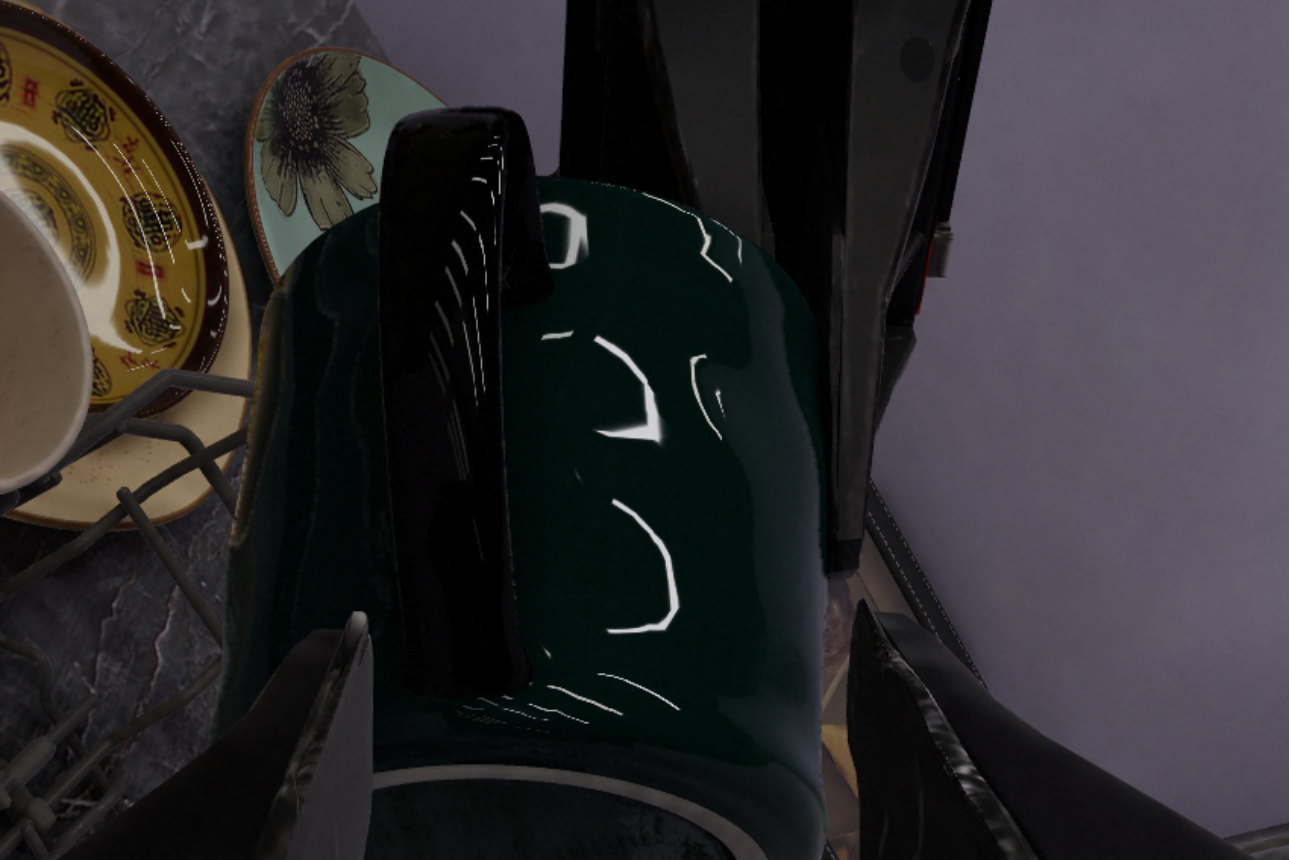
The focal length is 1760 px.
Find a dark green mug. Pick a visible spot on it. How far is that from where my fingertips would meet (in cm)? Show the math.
Where the fingertips would meet: pixel (608, 750), depth: about 18.1 cm
Dark green mug: pixel (604, 534), depth: about 21.5 cm
Forward = object depth - fingertip depth = 21.5 - 18.1 = 3.4 cm
Right of the fingertips: about 0.1 cm
Down from the fingertips: about -2.1 cm
Straight-line distance = sqrt(forward^2 + right^2 + down^2) = sqrt(3.4^2 + 0.1^2 + (-2.1)^2) = 4.0 cm
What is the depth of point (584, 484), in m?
0.22
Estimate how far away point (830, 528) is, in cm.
26.0
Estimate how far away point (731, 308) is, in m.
0.24
